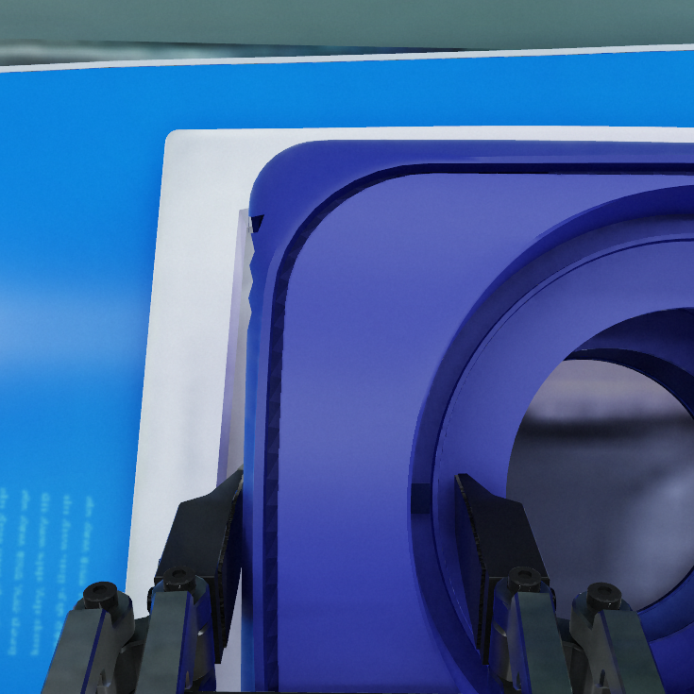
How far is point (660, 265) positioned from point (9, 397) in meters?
0.26

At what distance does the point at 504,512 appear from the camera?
0.18 meters

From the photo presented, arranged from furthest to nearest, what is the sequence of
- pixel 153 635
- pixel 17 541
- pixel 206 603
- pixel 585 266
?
1. pixel 17 541
2. pixel 585 266
3. pixel 206 603
4. pixel 153 635

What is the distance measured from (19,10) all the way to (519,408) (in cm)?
31.4

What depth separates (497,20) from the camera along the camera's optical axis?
395 mm

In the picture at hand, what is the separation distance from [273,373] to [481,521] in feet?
0.17

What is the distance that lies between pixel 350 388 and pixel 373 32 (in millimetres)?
268

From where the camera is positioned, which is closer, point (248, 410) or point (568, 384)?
point (248, 410)

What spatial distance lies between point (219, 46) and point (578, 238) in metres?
0.22

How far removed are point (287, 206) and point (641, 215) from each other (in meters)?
0.09

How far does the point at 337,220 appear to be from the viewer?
182mm

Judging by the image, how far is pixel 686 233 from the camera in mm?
206

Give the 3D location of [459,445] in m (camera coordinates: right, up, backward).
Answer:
(0.026, -0.023, -0.201)

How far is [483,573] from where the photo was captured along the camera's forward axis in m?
0.16

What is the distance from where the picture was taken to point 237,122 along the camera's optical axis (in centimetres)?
36.4

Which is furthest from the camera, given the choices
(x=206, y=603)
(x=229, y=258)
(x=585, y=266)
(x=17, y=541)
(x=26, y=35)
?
(x=26, y=35)

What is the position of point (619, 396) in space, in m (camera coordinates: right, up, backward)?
(0.105, -0.019, -0.336)

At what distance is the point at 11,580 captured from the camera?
0.34 m

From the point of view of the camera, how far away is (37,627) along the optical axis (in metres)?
0.34

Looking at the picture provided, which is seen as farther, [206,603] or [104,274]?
[104,274]

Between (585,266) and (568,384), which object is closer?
(585,266)

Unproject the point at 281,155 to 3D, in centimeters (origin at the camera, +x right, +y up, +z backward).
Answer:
(-1.5, 4.3, -19.9)

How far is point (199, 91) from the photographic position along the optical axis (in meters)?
0.36
